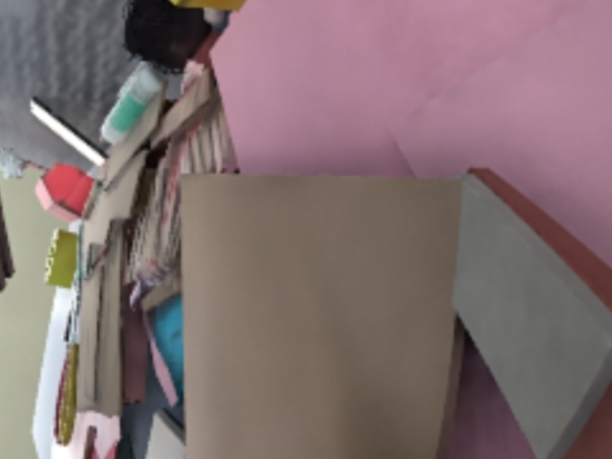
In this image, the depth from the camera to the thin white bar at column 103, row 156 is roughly 65.8cm.
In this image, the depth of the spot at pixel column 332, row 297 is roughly 10.8cm.
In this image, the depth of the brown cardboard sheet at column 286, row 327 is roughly 12.9cm.
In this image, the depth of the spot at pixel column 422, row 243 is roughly 8.2cm.
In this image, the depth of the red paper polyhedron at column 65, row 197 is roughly 68.3cm.
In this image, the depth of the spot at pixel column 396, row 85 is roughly 9.8cm.
